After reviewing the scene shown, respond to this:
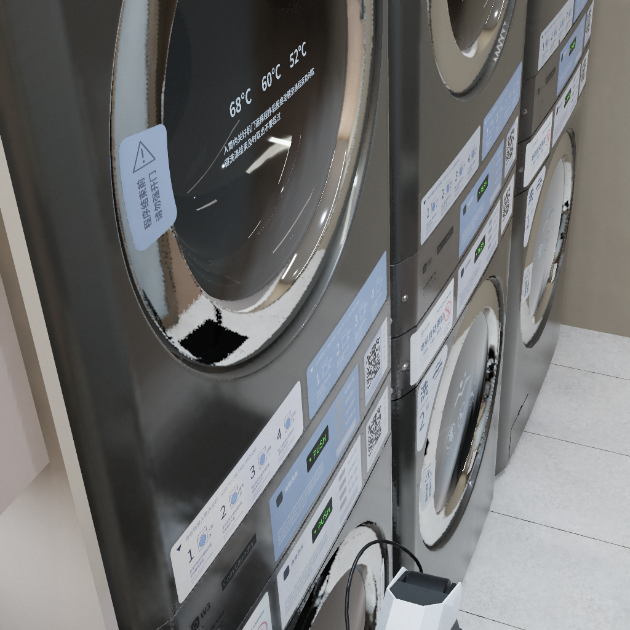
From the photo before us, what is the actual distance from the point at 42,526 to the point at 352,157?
0.59 metres

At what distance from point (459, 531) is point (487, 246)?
679 mm

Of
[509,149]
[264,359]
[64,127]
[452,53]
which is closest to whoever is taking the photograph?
[64,127]

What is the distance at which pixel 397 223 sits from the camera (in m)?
1.51

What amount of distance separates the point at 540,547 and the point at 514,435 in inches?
12.76

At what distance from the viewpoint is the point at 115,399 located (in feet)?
2.82

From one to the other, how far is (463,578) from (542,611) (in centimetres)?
19.4

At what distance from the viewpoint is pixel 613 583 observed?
8.030 feet

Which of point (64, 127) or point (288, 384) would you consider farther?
point (288, 384)

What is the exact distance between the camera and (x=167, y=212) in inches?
33.64

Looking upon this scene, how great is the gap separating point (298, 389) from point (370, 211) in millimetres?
268

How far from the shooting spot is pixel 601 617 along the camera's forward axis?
2.37 m

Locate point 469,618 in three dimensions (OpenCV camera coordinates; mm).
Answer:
(355, 699, 2384)

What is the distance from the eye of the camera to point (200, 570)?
106.2cm

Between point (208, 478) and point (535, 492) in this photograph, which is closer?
point (208, 478)

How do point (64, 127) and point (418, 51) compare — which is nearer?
point (64, 127)

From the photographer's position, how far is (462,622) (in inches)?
93.56

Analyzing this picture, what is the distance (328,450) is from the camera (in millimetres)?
1348

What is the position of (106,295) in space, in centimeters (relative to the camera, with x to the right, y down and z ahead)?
(-16.3, -1.5, 80.9)

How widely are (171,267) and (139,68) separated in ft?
0.58

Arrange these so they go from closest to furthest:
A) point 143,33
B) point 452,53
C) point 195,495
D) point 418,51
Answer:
point 143,33 < point 195,495 < point 418,51 < point 452,53

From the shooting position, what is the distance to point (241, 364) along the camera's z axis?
1.09m

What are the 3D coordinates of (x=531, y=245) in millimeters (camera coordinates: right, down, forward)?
(510, -165, 2443)
